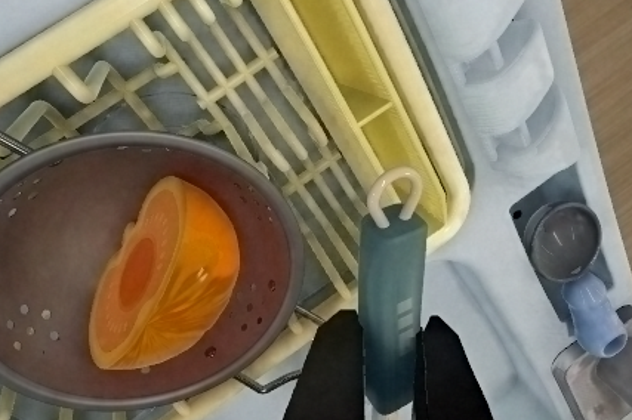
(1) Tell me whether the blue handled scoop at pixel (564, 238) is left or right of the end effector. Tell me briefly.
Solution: My answer: right.
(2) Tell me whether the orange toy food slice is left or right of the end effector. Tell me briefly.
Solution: My answer: left.
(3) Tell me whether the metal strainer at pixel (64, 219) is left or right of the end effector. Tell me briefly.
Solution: My answer: left.
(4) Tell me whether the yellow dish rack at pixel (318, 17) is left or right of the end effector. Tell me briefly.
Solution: My answer: left.
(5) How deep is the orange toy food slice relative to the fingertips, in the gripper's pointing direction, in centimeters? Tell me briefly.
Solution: 2.0 cm or so.
